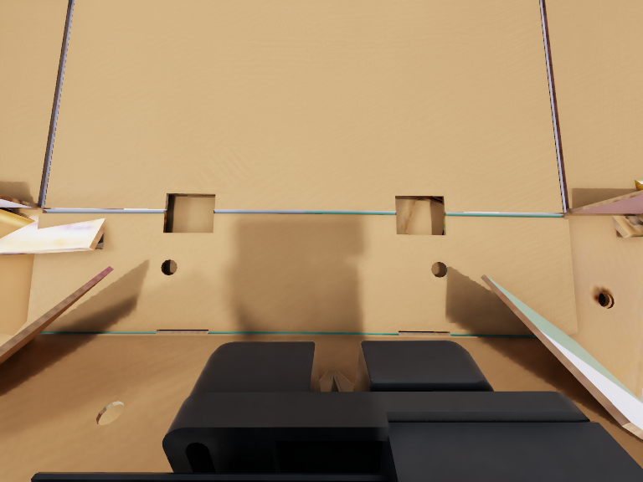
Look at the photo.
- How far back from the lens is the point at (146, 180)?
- about 0.192 meters
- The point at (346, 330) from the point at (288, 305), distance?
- about 0.046 meters
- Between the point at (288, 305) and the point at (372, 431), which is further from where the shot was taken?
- the point at (288, 305)
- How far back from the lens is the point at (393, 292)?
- about 0.184 meters
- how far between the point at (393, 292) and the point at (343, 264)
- about 0.041 meters
